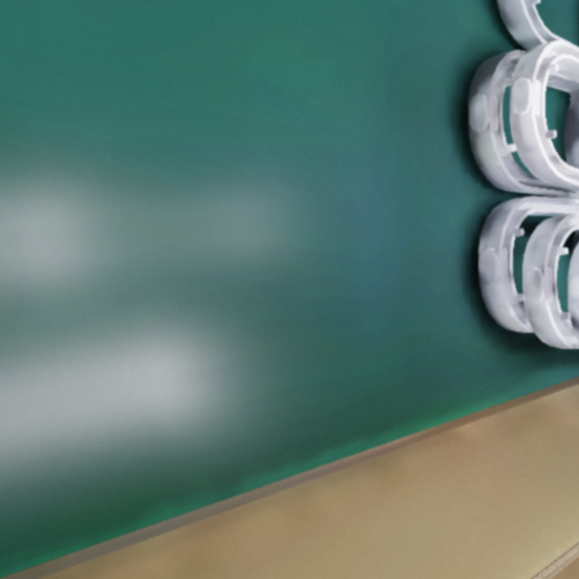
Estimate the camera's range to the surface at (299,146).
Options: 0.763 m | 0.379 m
0.379 m
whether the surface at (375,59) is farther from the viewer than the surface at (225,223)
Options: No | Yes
Yes
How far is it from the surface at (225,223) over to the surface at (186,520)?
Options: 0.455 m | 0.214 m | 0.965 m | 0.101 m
0.101 m
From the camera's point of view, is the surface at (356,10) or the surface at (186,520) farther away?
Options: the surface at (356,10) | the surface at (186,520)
the surface at (356,10)
